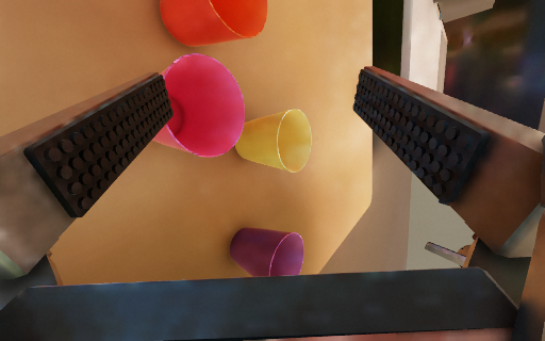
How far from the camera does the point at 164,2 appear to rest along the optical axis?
0.208m

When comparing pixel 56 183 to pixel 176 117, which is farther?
pixel 176 117

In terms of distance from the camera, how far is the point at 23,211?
46 mm

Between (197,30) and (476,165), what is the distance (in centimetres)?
22.7

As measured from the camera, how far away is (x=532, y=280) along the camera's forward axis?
1.9 centimetres

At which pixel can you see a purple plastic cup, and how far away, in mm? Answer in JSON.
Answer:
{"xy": [269, 245], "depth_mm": 272}

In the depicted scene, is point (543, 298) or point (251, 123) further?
point (251, 123)

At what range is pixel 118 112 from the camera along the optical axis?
0.072m

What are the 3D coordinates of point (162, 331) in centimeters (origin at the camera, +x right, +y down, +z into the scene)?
(-0.9, 1.3, 1.9)

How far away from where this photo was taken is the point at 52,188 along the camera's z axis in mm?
52

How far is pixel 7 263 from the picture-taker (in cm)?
4.4

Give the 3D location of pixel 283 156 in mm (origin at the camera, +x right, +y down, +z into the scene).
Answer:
(16, -20, 321)

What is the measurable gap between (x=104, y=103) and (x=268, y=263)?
0.233 m

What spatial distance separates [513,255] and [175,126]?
0.256m

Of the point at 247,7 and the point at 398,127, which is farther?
the point at 247,7

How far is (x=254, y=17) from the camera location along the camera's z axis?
0.225 m

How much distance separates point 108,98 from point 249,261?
0.828 ft

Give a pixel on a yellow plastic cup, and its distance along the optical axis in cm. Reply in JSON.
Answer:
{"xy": [268, 134], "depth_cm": 25.7}

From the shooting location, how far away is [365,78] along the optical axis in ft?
0.329
